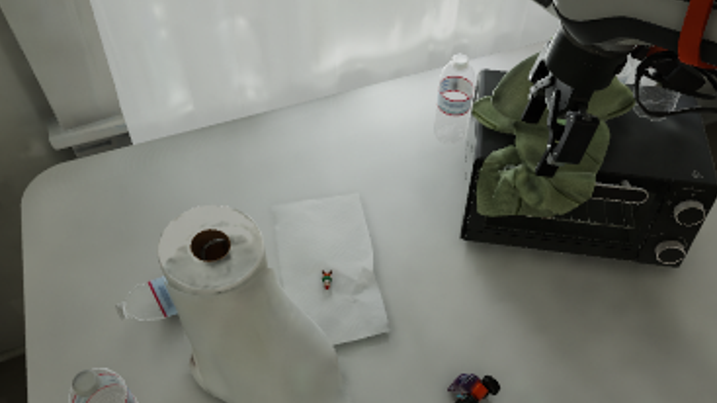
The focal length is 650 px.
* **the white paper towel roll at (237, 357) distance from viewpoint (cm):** 82.9
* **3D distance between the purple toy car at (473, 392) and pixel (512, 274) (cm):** 24.2
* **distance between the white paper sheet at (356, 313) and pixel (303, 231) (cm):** 18.0
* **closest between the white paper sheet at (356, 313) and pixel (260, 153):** white paper sheet at (356, 313)
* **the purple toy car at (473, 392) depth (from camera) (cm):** 89.9
